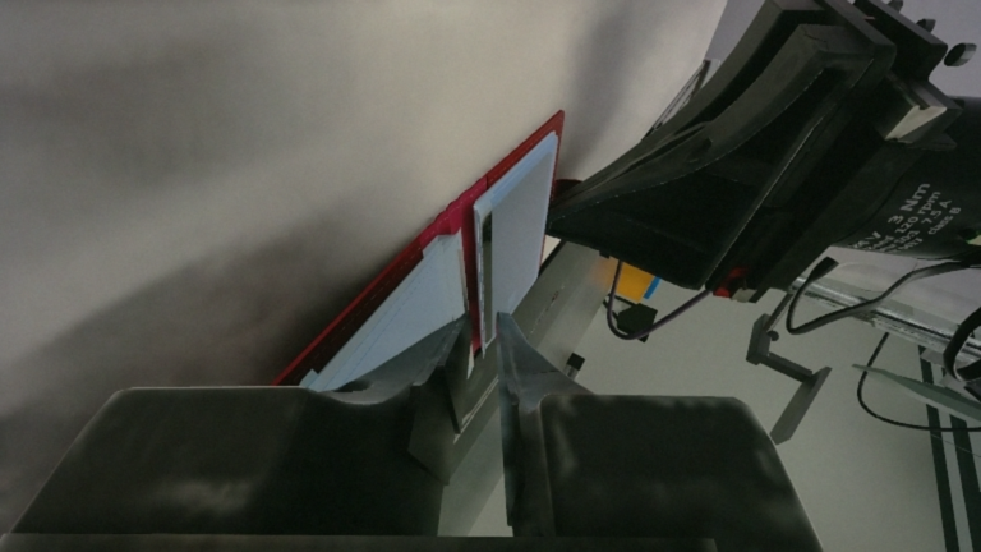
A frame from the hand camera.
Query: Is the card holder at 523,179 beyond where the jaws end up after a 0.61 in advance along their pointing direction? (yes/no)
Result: yes
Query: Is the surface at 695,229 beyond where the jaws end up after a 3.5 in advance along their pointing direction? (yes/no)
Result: no
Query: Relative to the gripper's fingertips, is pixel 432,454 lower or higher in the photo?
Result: lower
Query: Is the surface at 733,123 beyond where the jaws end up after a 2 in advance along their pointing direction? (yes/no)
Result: no
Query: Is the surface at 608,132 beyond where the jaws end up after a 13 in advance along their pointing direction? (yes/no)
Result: no
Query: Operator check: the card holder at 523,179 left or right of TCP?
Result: right
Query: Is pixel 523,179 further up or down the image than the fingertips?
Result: up
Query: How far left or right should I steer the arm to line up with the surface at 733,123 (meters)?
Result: 0.084 to the right
